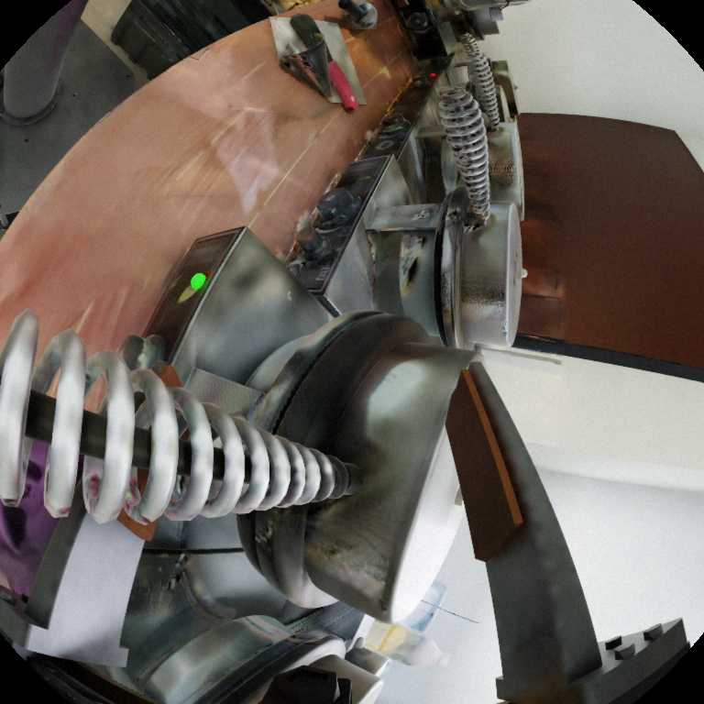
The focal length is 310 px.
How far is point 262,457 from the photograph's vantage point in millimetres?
64

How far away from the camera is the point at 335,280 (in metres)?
0.306

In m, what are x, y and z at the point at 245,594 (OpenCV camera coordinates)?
(-0.113, 0.256, 0.244)

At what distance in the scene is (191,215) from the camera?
0.257 m

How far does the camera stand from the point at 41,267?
0.482 feet

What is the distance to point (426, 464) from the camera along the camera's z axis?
4.24 inches

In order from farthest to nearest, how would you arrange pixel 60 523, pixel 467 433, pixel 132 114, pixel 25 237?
pixel 132 114
pixel 25 237
pixel 467 433
pixel 60 523

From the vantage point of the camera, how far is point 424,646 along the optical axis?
364 mm

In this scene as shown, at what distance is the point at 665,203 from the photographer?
456 mm

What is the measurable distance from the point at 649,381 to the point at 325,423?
61.4 centimetres

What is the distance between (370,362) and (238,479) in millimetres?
102

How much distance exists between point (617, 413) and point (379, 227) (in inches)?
19.87

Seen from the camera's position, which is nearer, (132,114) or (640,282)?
(132,114)

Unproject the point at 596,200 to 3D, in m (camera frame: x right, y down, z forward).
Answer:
(0.639, -0.397, 0.565)

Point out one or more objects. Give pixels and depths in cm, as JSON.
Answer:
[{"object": "waffle iron", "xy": [313, 466], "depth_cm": 8.4}, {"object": "metal cone form", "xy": [366, 19], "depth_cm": 33.5}, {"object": "silver-grey sheet", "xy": [316, 68], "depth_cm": 29.6}, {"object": "spatula", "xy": [339, 87], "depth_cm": 37.1}]

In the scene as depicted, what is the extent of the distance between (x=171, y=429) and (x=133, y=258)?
258 mm

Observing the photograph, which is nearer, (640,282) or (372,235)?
(372,235)

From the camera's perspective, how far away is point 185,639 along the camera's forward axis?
0.175 meters
